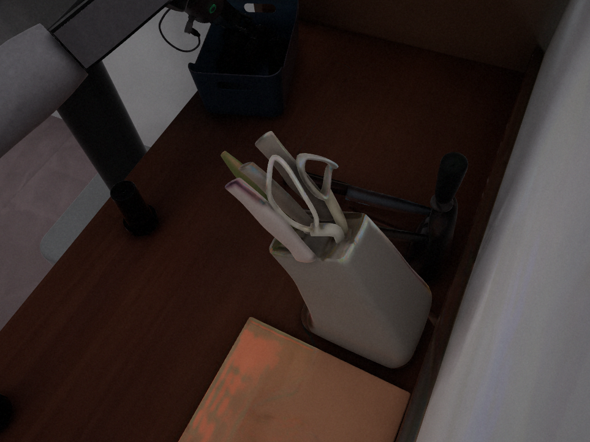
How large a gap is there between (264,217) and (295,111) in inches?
19.15

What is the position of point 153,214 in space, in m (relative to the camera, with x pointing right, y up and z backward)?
(-0.234, 0.011, -0.791)

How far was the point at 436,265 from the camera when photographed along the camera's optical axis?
0.69 m

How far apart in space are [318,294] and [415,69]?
0.59 meters

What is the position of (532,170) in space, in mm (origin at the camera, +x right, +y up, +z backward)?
(221, 47, -451)

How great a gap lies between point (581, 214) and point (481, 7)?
77.7 cm

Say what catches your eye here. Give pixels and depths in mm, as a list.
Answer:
- white kitchen scissors (302, 158): 480 mm
- white handled knife (296, 247): 507 mm

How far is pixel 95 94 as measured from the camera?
960mm

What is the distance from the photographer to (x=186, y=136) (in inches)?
35.77

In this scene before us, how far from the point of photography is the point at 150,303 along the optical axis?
2.377 ft

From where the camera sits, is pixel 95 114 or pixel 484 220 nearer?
pixel 484 220

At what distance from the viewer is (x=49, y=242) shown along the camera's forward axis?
140.0cm

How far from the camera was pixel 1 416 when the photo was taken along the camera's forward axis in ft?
2.06

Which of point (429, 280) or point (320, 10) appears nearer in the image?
point (429, 280)

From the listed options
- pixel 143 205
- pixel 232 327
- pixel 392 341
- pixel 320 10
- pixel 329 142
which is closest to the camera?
pixel 392 341

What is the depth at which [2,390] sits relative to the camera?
0.67 m

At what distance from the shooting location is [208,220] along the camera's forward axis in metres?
0.80

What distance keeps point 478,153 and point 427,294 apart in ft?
1.10
